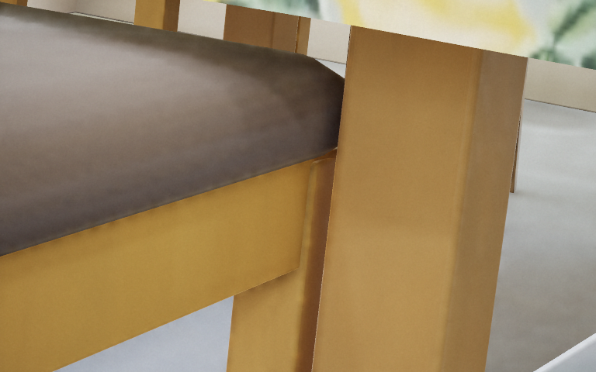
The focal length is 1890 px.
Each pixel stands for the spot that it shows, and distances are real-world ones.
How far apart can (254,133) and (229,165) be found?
0.023 meters

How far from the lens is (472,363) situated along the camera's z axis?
94.4 centimetres

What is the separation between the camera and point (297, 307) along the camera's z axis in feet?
3.082

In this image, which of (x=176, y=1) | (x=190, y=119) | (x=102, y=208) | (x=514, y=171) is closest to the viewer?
(x=102, y=208)

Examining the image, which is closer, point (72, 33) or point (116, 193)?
point (116, 193)

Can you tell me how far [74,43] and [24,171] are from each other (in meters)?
0.172

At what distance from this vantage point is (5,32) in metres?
0.865

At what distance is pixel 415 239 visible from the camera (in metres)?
0.896

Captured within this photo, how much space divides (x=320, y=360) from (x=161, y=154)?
7.55 inches

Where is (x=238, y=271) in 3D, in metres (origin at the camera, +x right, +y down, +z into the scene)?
(-0.028, 0.040, 0.878)

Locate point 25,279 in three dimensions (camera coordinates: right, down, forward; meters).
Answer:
(-0.104, 0.036, 0.724)

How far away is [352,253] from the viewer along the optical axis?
913 millimetres

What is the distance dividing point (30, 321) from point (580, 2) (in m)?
0.258

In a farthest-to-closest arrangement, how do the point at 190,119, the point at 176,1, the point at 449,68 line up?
the point at 176,1 > the point at 449,68 > the point at 190,119

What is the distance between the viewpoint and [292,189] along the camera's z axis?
2.989 feet

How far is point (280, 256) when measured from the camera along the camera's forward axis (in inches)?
35.98

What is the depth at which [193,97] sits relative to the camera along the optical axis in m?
0.821

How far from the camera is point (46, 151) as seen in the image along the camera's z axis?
71.8cm

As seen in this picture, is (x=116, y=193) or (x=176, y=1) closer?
(x=116, y=193)

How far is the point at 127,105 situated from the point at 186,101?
42 mm

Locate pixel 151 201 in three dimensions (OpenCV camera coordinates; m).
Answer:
(-0.061, 0.006, 0.783)

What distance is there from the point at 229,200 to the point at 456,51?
126 millimetres

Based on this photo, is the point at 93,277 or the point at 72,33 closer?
the point at 93,277
